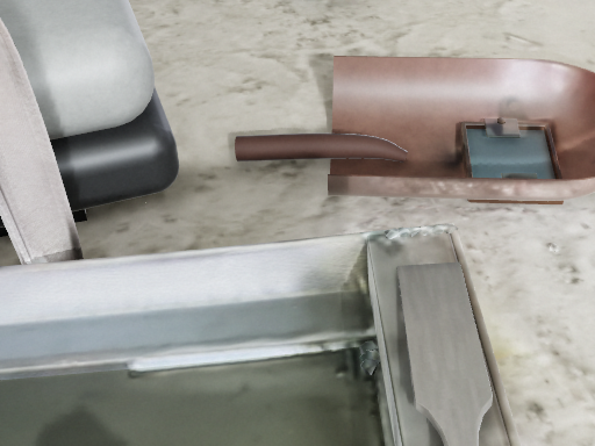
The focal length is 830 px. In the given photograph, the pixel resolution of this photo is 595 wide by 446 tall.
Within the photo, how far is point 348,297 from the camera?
1.720 feet

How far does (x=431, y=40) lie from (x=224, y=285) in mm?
616

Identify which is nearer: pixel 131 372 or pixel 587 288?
pixel 131 372

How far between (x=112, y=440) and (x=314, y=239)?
0.164 m

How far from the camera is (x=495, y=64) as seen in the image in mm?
866

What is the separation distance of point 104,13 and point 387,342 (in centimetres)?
38.5

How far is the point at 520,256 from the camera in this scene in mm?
743

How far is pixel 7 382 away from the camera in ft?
1.651

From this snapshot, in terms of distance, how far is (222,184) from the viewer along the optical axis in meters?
0.827

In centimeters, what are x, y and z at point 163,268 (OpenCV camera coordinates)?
(-8.2, 2.8, 50.9)

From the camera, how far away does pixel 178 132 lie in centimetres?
89.5

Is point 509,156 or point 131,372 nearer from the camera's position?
point 131,372

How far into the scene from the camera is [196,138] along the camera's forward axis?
886mm

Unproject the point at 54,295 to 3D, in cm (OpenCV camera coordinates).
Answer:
(-15.2, 4.5, 51.9)

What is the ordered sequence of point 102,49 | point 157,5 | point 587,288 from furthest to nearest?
point 157,5 > point 587,288 > point 102,49

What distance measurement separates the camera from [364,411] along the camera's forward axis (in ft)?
1.531

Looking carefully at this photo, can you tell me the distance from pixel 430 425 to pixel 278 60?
2.221ft
